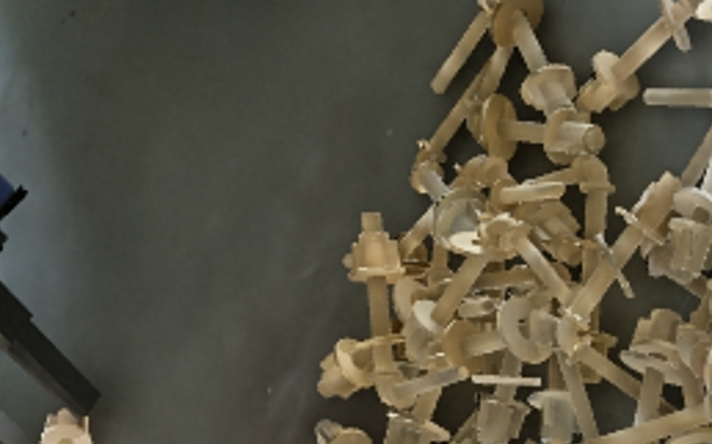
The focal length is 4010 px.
### What's the distance to point x=238, y=130 from the camera position in cm? Format: JSON
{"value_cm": 188}

### What's the camera's distance to point x=652, y=277 in cm? Format: JSON
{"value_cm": 164}

### what is distance of point x=282, y=310 to the camera
Measure in cm. Format: JSON
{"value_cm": 182}

### How far from the camera would you say point x=465, y=235 is in cm? Format: JSON
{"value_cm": 168}

### Is the camera more than 90 centimeters away from point x=534, y=290? Format: JSON
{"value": true}

